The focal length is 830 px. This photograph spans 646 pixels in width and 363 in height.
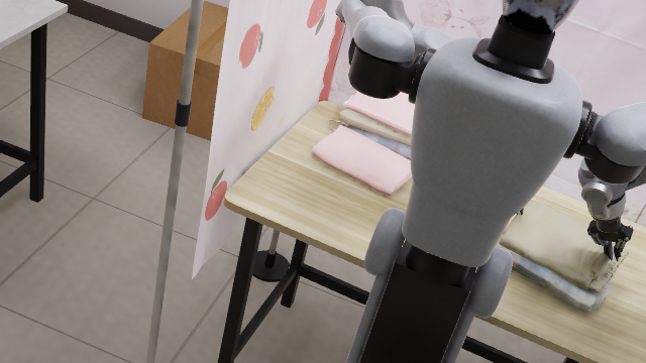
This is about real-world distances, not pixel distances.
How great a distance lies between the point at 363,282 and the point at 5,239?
1.216 metres

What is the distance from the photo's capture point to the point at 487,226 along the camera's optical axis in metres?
1.461

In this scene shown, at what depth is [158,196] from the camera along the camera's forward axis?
3.091 metres

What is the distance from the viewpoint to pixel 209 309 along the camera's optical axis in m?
2.678

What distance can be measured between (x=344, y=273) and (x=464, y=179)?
1586 mm

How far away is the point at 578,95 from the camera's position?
54.41 inches

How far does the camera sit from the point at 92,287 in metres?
2.646

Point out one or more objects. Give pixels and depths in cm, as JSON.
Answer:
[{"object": "beige scarf", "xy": [370, 127], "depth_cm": 221.2}, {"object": "pink scarf", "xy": [381, 171], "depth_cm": 210.6}]

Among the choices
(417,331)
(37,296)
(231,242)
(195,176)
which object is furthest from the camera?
(195,176)

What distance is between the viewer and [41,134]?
277.2 centimetres

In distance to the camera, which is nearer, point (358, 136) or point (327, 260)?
point (358, 136)

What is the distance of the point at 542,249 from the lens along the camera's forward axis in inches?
74.49

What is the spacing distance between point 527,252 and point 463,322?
1.106ft

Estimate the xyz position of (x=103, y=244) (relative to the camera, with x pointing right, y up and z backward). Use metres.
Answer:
(-0.742, -0.213, -2.819)

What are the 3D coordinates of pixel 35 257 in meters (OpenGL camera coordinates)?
(-0.931, -0.247, -2.703)

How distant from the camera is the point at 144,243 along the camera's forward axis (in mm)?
2865

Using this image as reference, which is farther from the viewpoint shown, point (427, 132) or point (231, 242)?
point (231, 242)

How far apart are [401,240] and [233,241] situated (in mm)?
1427
